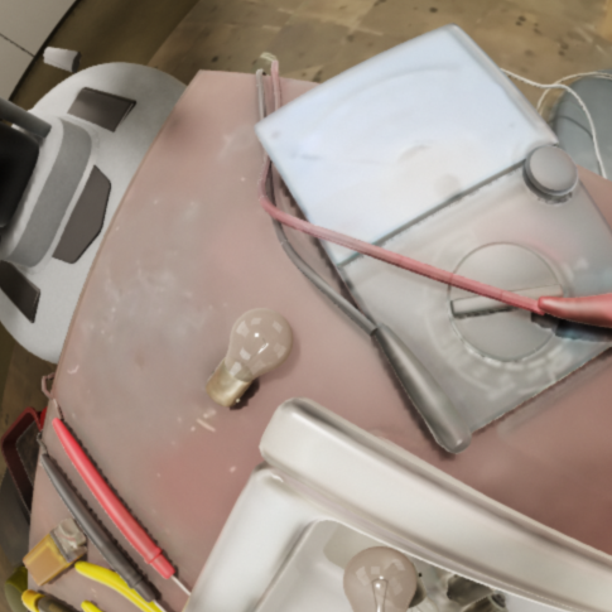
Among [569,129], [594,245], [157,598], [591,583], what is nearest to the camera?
[591,583]

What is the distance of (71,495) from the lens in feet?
0.636

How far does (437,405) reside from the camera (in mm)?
106

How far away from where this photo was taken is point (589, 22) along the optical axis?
0.597 metres

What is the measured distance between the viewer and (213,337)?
180 millimetres

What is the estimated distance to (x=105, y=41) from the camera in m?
0.990

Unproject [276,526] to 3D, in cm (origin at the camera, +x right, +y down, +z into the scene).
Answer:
(-0.6, 3.9, 6.4)

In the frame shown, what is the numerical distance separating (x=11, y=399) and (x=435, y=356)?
1.261 meters

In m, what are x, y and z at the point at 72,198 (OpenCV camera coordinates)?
(-0.373, -0.176, 0.561)

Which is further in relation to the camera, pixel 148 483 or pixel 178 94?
pixel 178 94

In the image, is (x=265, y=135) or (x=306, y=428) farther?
(x=265, y=135)

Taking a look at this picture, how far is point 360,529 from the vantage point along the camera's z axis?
0.061m

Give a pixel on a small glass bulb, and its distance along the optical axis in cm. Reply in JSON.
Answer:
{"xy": [389, 598], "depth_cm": 9.9}

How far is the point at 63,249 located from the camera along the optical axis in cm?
56.4

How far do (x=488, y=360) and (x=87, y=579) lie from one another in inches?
10.85

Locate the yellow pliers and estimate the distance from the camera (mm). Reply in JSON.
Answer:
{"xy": [107, 579], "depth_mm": 182}

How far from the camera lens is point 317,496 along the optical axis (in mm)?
64

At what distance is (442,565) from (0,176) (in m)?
0.628

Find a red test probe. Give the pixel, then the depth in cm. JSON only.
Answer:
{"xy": [123, 521], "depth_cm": 17.8}

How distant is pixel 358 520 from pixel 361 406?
0.317ft

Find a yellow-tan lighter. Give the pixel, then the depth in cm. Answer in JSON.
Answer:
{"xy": [54, 541], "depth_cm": 19.5}
